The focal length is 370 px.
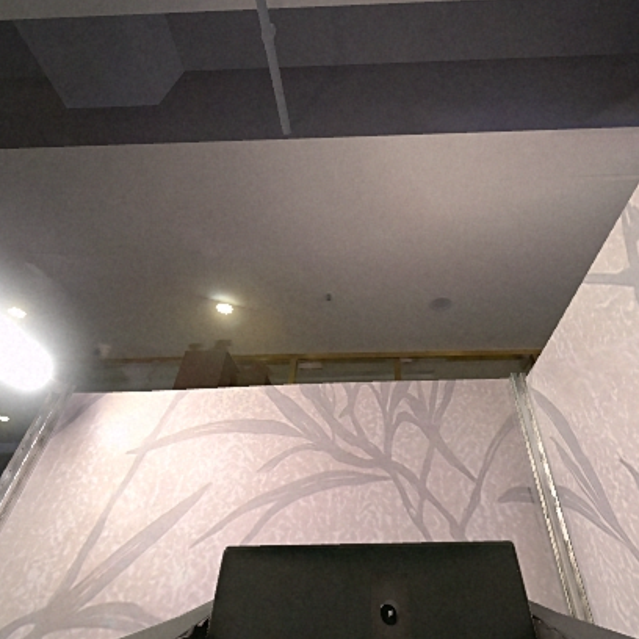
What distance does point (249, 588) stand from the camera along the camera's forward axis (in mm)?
86

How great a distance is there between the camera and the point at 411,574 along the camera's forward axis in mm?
81

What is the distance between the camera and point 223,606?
8.5 centimetres

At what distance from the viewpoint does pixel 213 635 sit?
0.083 meters

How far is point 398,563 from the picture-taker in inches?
3.28

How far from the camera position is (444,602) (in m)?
0.077

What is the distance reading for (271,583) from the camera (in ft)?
0.281

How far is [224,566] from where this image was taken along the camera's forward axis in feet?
0.295

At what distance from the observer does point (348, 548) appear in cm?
8.7
